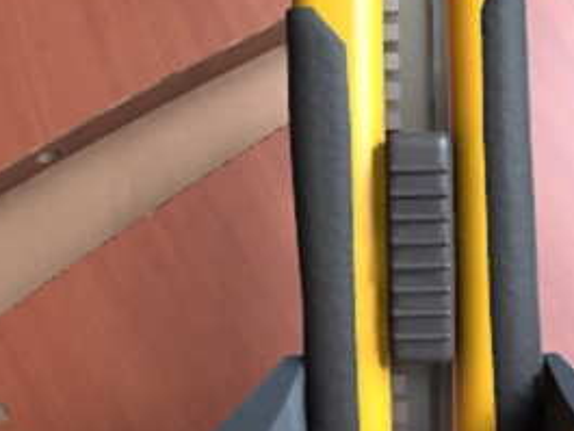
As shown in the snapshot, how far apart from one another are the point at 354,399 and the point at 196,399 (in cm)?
9.7

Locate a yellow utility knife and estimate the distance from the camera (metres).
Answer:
[380,271], 0.102 metres

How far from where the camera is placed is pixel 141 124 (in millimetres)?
221

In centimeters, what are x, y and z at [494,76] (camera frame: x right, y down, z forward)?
(2.9, -2.0, 9.5)

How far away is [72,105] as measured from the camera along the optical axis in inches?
8.10

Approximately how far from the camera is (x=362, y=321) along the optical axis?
3.96 inches

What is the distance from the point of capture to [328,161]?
0.099m

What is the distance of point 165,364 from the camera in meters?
0.191

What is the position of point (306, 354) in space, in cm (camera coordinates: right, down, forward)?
(0.3, 2.1, 10.4)

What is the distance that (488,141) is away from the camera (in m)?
0.096

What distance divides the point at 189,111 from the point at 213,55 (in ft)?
0.079

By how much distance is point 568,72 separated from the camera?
7.29 inches

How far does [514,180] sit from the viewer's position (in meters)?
0.095
